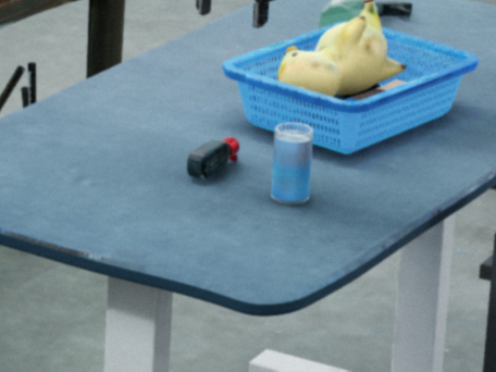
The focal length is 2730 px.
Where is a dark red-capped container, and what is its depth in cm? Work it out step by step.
Pixel: (220, 155)
Edge pixels: (200, 145), (216, 172)
Size in the image = sqrt((216 - 200)^2 + (172 - 145)^2) = 31 px
Real size ≈ 4.7 cm
Depth = focal length * real size / size in the image = 2730 * 4.7 / 31 = 413.9 cm
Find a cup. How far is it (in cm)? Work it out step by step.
Pixel: (294, 157)
Edge pixels: (289, 204), (294, 123)
Size in the image = sqrt((294 - 289)^2 + (204 - 123)^2) = 81 px
Real size ≈ 11.6 cm
Depth = focal length * real size / size in the image = 2730 * 11.6 / 81 = 391.0 cm
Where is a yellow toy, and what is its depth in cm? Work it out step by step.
Pixel: (345, 46)
Edge pixels: (323, 33), (352, 93)
Size in the image = sqrt((352 - 323)^2 + (93 - 33)^2) = 67 px
Real size ≈ 10.2 cm
Depth = focal length * real size / size in the image = 2730 * 10.2 / 67 = 415.6 cm
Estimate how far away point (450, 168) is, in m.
4.040
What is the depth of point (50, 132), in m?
4.077
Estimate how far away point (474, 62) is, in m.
4.216
